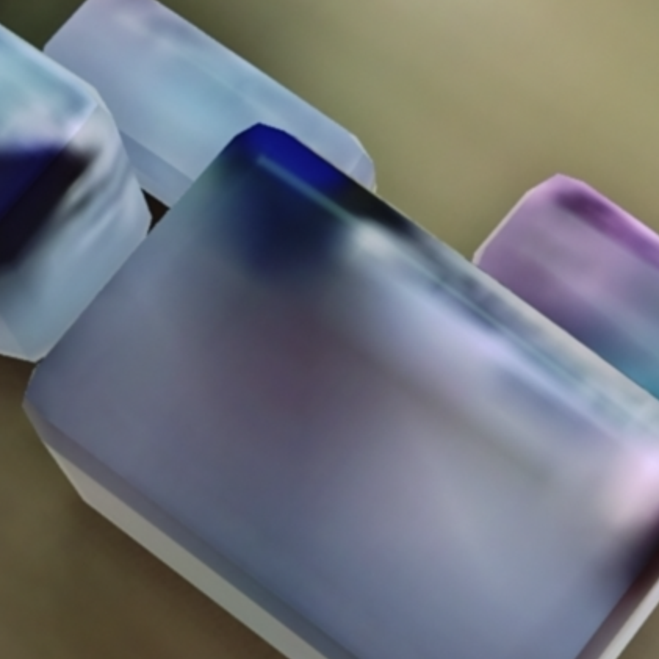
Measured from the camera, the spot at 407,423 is 227 mm away.
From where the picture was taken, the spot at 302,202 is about 236 mm away.
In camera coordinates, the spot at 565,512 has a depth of 223 mm.
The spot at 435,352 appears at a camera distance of 229 mm.
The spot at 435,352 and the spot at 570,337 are 17 mm apart.
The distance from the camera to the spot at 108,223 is 259 mm.
